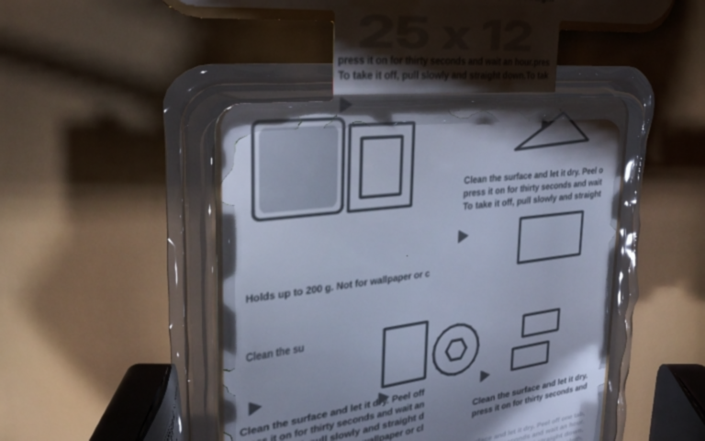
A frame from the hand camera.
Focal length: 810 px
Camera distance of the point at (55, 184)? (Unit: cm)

Maybe 17 centimeters.

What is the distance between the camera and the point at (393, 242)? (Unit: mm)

133 millimeters.

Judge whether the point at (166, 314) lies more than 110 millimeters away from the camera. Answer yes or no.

yes

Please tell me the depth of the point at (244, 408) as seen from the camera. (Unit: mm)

Its depth is about 126 millimeters.

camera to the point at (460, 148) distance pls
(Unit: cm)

About 14 centimeters from the camera.

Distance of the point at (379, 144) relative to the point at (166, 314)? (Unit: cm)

About 7 centimeters apart.

